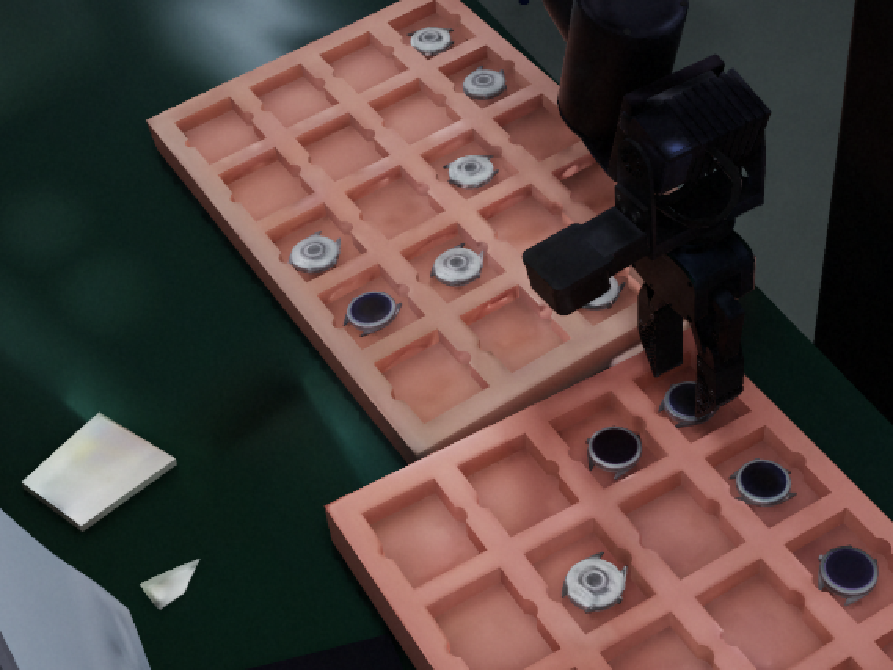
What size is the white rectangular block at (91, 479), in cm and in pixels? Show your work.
Physical span ≈ 8.6 cm
Edge pixels: (56, 511), (139, 436)
Span in the image = √((139 − 56)² + (511 − 436)²) = 112 px
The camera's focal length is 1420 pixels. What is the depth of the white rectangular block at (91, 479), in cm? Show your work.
Depth = focal length × physical span / span in the image = 1420 × 8.6 / 112 = 109.0 cm
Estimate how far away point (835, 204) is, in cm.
128.4
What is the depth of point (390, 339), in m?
1.162
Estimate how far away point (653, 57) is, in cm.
93.9
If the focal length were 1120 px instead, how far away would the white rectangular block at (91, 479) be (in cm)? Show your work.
Depth = focal length × physical span / span in the image = 1120 × 8.6 / 112 = 86.0 cm
